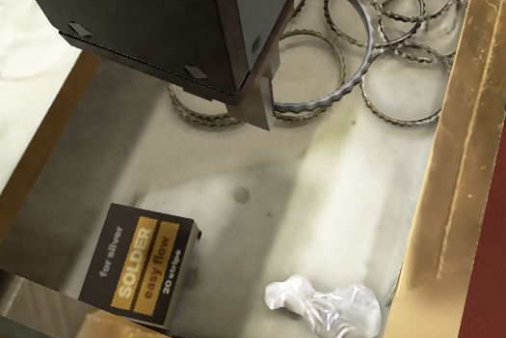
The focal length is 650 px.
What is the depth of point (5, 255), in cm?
41.0
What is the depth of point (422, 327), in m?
0.298
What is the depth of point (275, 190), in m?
0.421
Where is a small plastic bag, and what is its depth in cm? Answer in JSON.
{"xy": [343, 316], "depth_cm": 36.8}
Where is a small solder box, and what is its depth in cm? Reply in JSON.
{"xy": [148, 259], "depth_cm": 38.4}
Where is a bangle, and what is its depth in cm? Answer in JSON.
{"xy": [338, 34], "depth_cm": 45.7}
